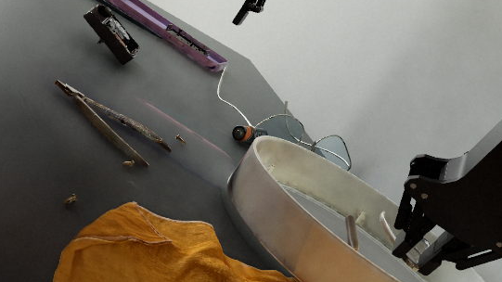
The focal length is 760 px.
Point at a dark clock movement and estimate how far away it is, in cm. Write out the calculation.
Location: (116, 44)
Endpoints: (90, 9), (130, 60)
Size in pixels = √((130 - 90)² + (60 - 9)²) = 65 px
Real size ≈ 5.6 cm
Distance = focal length · real size / size in pixels = 760 · 5.6 / 65 = 65.5 cm
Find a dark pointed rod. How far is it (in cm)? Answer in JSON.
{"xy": [104, 2], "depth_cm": 83.4}
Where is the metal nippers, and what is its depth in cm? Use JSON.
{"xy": [100, 123], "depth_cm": 49.2}
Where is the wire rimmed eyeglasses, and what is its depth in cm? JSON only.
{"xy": [333, 152], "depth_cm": 73.3}
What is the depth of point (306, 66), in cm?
103.1
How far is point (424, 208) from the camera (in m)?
0.495
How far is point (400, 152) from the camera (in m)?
0.785
